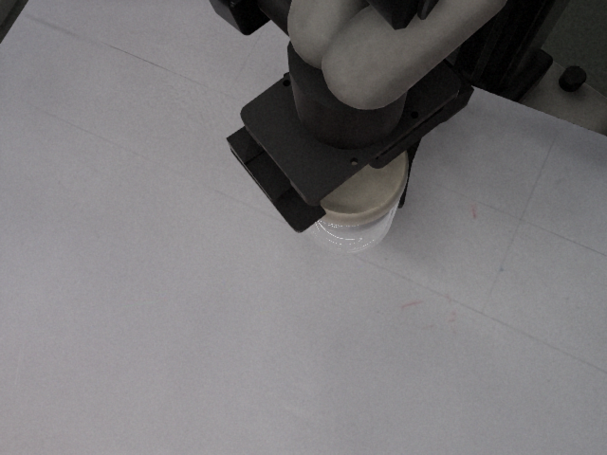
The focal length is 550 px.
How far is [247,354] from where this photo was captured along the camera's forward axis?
0.48 m

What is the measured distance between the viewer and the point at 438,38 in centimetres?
19.6

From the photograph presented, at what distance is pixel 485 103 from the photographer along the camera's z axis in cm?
51.6

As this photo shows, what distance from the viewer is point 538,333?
463 millimetres

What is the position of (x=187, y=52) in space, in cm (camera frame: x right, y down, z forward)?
(-11.7, -17.6, 55.3)

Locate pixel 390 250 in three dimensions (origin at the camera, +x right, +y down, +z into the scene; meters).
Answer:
(0.077, 0.021, 0.489)

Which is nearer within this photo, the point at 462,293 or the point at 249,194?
the point at 462,293

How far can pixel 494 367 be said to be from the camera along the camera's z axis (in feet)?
1.50

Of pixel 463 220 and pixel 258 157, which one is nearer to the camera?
pixel 258 157

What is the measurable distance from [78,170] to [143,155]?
0.07m

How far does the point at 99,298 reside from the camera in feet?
1.64

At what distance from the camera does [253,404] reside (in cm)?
46.6

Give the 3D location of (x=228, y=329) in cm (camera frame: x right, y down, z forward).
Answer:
(-6.6, 9.0, 48.3)

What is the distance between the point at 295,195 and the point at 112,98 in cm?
32.2

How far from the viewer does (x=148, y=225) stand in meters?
0.51

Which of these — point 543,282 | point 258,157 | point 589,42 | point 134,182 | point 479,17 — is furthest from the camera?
point 589,42

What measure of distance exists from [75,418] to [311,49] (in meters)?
0.40

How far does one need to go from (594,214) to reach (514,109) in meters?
0.12

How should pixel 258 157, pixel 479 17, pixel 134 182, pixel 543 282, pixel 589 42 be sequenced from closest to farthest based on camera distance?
pixel 479 17 < pixel 258 157 < pixel 543 282 < pixel 134 182 < pixel 589 42

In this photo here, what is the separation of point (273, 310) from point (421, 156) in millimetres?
195

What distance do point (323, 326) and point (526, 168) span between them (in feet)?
0.76

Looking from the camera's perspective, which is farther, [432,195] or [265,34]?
[265,34]

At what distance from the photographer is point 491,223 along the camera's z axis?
0.49 metres
